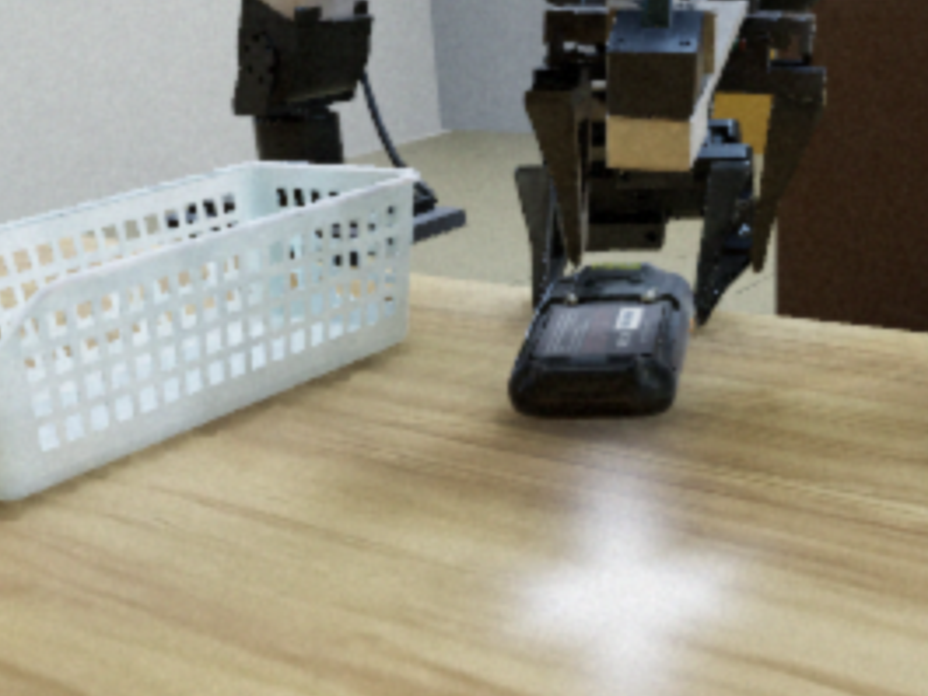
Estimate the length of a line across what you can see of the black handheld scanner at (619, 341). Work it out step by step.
True span ~ 7.2 cm
Opposite edges: (525, 341), (689, 341)
Span in pixels = 689 - 525 = 164 px
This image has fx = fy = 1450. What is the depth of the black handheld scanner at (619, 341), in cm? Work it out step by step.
Distance = focal length * true span / span in pixels = 1450 * 7.2 / 164 = 63.7 cm
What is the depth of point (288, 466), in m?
0.58
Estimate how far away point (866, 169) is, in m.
1.28
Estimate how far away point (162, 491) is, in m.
0.57
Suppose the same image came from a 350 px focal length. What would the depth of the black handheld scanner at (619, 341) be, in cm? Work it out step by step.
Distance = focal length * true span / span in pixels = 350 * 7.2 / 164 = 15.4 cm
